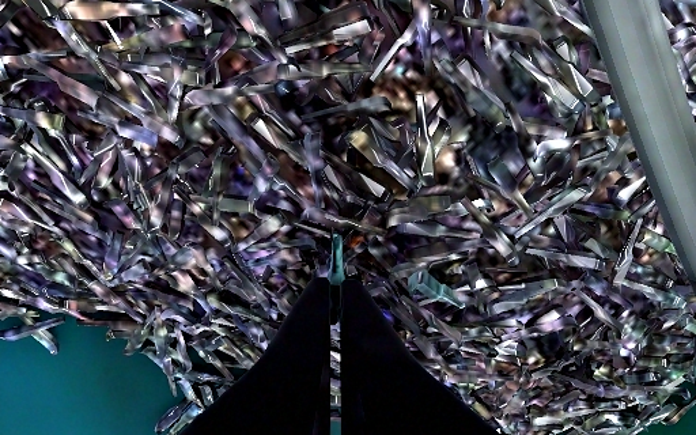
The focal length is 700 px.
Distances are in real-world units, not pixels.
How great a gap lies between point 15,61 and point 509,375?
0.331 feet

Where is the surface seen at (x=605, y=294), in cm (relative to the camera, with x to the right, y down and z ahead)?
(4.6, 1.4, 12.5)

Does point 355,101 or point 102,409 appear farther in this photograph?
point 102,409

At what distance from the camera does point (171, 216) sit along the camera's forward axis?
0.12 meters

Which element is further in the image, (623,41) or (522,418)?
(522,418)

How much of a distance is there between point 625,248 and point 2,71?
0.349 ft

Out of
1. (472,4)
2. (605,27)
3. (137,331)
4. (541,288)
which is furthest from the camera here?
(137,331)

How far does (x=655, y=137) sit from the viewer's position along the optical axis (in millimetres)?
77

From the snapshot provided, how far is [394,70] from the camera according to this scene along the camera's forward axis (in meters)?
0.11

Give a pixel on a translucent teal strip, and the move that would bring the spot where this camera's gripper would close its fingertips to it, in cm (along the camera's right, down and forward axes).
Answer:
(430, 283), offset (1.6, -0.4, -0.1)

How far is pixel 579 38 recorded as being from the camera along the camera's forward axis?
10.9 centimetres

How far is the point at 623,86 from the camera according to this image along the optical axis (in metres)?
0.07

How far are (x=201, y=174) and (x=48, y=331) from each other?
5.8 centimetres

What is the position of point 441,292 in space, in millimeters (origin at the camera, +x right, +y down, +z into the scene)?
(16, 13, 118)

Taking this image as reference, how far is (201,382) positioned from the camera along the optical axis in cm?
15.6

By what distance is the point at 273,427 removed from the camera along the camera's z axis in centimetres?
6.6

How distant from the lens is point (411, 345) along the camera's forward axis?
13.9cm

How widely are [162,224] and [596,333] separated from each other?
0.08 metres
